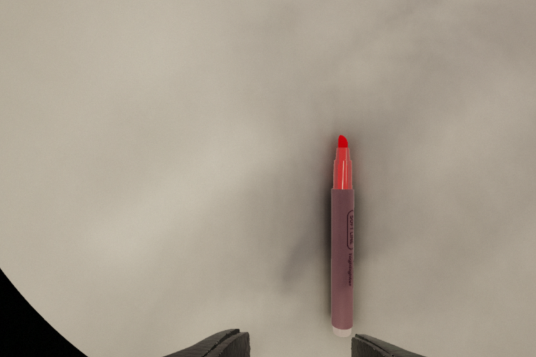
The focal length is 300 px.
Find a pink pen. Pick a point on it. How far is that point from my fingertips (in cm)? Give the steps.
Where the fingertips would meet: at (294, 328), depth: about 11.0 cm
Pink pen: at (344, 325), depth: about 14.9 cm
Forward = object depth - fingertip depth = 14.9 - 11.0 = 3.9 cm
Right of the fingertips: about 2.6 cm
Down from the fingertips: about 2.0 cm
Distance = sqrt(forward^2 + right^2 + down^2) = sqrt(3.9^2 + 2.6^2 + 2.0^2) = 5.1 cm
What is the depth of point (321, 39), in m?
0.162
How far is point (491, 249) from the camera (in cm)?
16.5
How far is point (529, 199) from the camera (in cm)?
16.6
